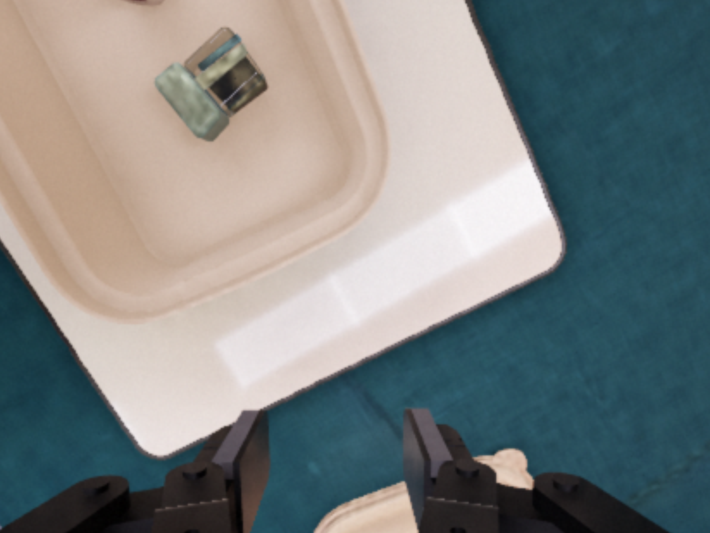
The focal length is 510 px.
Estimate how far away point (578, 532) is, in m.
0.091
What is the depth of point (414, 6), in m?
0.203
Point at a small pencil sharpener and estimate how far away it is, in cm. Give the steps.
Position in the image: (190, 90)
Opposite edges: (177, 114), (204, 91)
Size in the image = √((204 - 177)² + (114 - 91)²) = 35 px
True size ≈ 1.3 cm
Depth = focal length × true size / size in the image = 510 × 1.3 / 35 = 18.9 cm
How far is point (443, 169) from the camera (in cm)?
21.8
